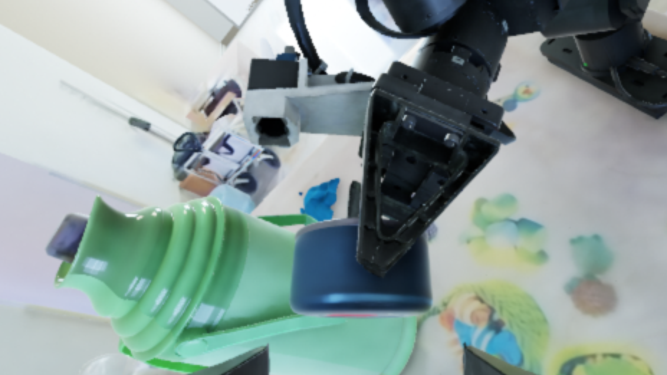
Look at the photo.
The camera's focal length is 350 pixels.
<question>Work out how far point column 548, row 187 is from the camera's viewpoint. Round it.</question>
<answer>16 inches</answer>
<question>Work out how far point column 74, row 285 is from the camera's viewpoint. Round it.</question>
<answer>11 inches</answer>
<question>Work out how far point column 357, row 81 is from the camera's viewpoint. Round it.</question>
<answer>9 inches</answer>
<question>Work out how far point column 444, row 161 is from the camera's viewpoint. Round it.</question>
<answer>6 inches</answer>
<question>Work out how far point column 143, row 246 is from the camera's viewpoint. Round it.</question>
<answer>11 inches</answer>
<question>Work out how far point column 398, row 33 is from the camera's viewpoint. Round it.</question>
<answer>9 inches</answer>
